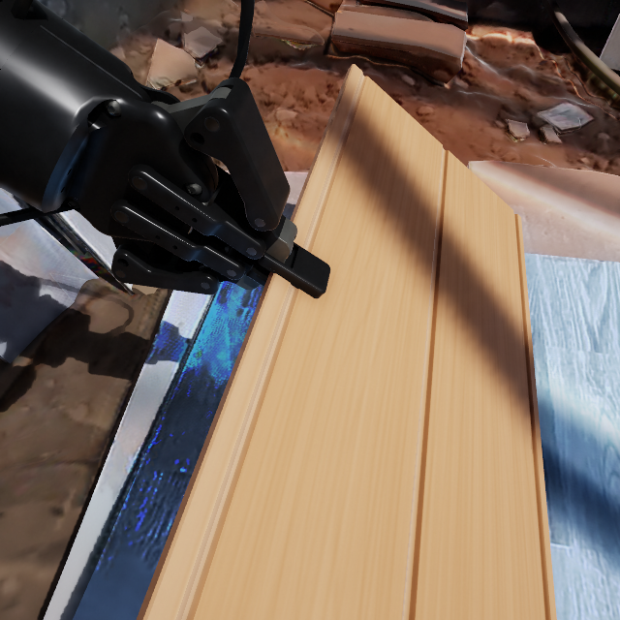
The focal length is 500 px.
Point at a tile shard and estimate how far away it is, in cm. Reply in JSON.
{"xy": [175, 67], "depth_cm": 92.2}
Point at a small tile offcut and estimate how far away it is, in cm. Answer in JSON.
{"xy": [566, 123], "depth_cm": 81.0}
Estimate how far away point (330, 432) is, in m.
0.225
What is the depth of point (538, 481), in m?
0.306
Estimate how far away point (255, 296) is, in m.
0.475
